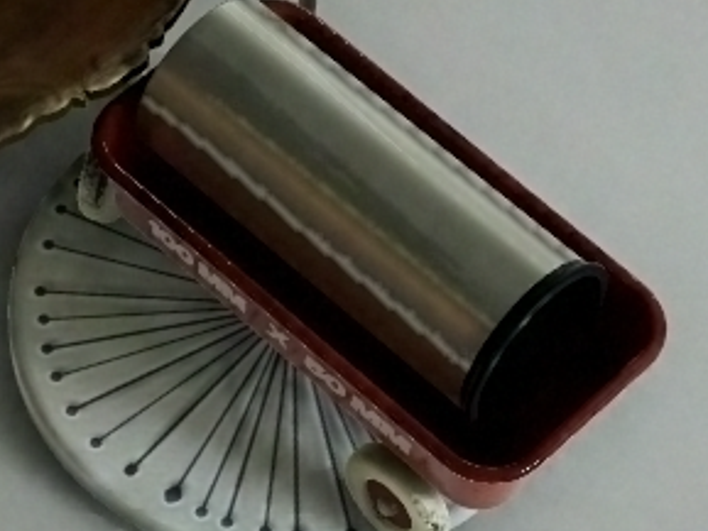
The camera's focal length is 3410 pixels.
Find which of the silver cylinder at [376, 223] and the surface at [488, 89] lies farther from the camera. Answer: The surface at [488, 89]
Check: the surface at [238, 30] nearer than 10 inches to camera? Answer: Nope
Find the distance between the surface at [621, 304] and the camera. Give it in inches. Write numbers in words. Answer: Twenty-three inches
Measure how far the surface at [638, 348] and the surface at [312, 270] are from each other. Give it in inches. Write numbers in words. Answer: Two inches
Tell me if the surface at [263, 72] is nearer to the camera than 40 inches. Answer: Yep
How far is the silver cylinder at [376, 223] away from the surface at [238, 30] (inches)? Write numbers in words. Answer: Two inches
